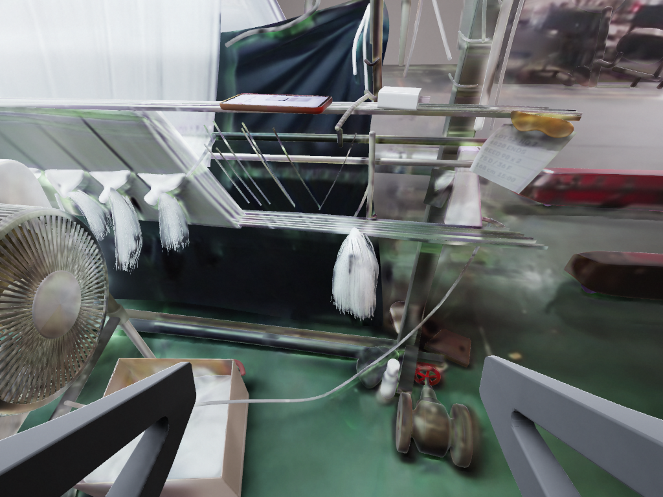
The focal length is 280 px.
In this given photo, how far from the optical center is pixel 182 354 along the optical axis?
1145mm

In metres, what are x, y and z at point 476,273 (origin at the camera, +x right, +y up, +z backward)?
(0.759, -0.131, -1.486)

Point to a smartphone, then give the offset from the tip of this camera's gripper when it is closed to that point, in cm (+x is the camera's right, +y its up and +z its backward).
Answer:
(284, 106), offset (-7.0, 24.8, -32.8)

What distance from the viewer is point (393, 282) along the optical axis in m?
1.444

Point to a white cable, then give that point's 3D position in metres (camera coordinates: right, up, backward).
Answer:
(266, 400), at (-0.181, -0.423, -0.789)

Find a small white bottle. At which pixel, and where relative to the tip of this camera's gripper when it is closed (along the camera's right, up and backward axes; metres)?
[390,388], offset (0.195, -0.430, -0.861)

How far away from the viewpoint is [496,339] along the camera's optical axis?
1176 mm

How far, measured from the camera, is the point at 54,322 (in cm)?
46.8

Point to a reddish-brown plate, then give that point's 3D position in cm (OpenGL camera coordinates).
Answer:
(458, 350), at (49.8, -40.1, -111.4)

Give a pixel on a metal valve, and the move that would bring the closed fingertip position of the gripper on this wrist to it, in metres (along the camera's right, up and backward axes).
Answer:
(418, 421), offset (0.252, -0.465, -0.738)

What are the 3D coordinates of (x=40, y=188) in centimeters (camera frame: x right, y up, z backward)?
(-54.9, 11.3, -53.4)

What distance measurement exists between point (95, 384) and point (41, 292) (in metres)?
0.865

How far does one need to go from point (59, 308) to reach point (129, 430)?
0.595m

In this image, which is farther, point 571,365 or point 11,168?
point 571,365

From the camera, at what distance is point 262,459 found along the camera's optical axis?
2.831ft

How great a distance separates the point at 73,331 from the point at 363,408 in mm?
840

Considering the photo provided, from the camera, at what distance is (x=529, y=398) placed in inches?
2.59

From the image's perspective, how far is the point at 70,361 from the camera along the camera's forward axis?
51.3cm

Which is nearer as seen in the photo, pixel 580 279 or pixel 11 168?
pixel 11 168

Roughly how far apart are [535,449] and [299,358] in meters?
1.137

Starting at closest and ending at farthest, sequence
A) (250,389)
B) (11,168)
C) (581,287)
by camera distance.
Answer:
(11,168) → (250,389) → (581,287)

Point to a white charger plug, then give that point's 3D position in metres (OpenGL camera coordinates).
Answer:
[412,101], at (0.117, 0.214, -0.411)

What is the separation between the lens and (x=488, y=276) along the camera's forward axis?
1.466m
